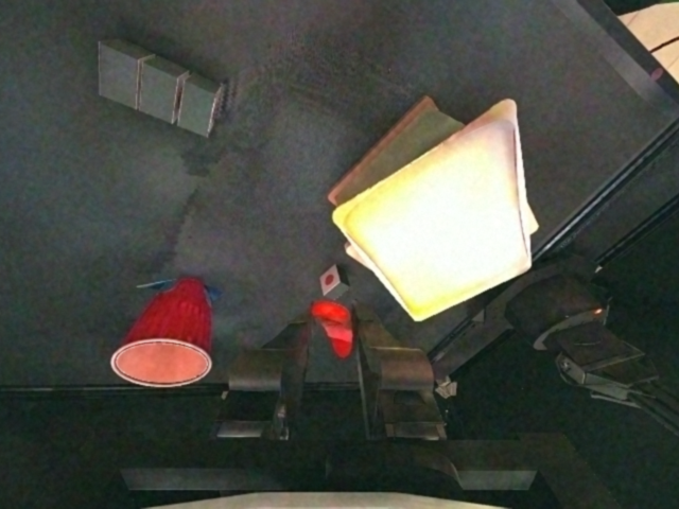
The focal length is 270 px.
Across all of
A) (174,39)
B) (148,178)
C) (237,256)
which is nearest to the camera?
(174,39)

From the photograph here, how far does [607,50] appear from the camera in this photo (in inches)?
11.19

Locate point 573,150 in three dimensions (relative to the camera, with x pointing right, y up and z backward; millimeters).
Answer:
(308, 138, -358)

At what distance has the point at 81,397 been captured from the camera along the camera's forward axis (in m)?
0.473

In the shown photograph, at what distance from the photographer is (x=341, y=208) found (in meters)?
0.200

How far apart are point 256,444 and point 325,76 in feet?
0.907

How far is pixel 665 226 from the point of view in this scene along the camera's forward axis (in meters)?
0.491

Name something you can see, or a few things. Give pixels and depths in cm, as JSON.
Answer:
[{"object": "red cup", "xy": [167, 335], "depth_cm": 28.4}, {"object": "red utensil", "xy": [341, 320], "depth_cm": 13.9}, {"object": "grey-green block", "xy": [125, 86], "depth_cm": 19.3}, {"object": "cream-white tray", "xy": [438, 249], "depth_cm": 26.5}]

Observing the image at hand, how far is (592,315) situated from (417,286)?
0.359 meters

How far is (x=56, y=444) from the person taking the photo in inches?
16.72

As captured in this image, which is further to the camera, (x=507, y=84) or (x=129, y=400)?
(x=129, y=400)

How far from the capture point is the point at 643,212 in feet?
1.572

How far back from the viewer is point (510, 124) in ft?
0.600

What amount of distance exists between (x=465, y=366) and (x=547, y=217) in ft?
1.658

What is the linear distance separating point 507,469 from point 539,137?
38.5cm

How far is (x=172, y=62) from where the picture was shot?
217mm

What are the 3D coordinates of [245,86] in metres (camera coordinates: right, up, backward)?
(-0.085, 0.150, -0.238)

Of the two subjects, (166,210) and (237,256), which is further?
(237,256)
